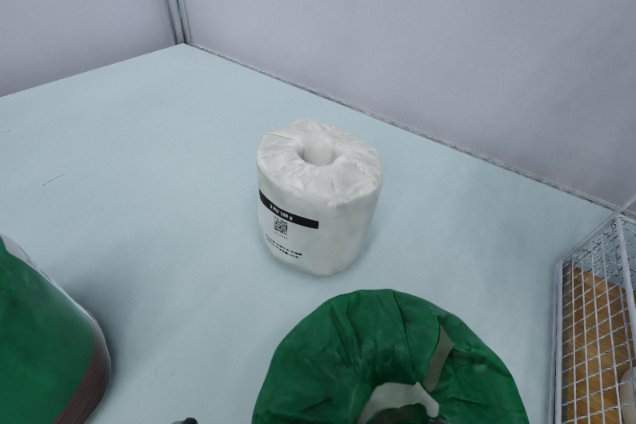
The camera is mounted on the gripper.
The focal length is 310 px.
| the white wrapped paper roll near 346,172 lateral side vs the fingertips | right |
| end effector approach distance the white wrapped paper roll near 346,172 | 6.6 in |
